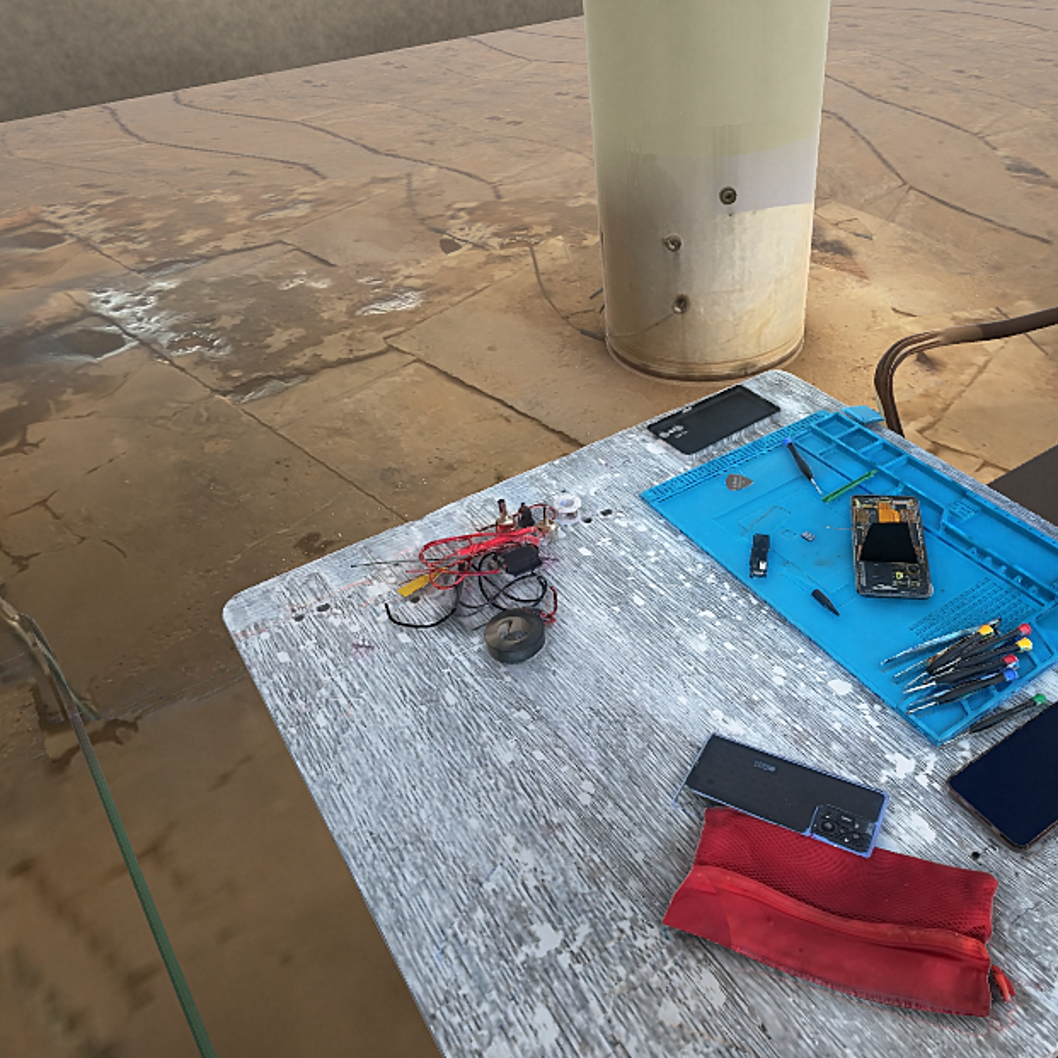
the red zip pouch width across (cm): 10.4
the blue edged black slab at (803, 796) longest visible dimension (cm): 16.1
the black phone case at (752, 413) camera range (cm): 123.1
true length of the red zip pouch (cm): 22.1
